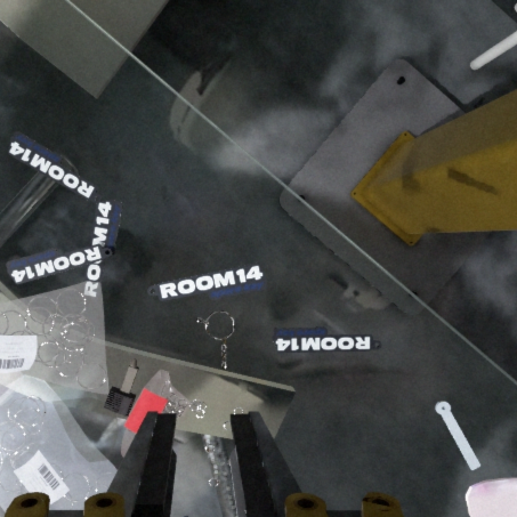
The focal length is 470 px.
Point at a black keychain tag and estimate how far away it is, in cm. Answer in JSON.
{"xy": [185, 287], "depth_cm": 39.3}
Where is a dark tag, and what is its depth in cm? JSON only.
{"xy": [39, 159], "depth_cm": 38.7}
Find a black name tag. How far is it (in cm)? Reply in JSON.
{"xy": [27, 271], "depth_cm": 39.2}
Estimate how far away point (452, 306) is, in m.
1.164
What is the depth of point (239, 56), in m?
1.127
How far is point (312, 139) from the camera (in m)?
1.139
